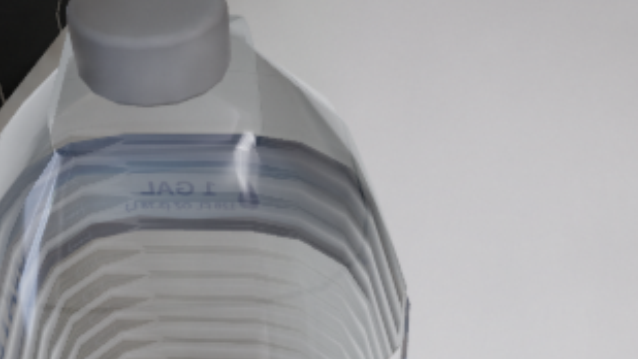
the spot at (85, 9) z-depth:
9 in
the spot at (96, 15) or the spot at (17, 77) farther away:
the spot at (17, 77)
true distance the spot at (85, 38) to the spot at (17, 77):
20 in
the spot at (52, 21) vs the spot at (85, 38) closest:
the spot at (85, 38)
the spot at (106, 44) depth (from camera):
9 in
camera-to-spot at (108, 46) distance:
9 in
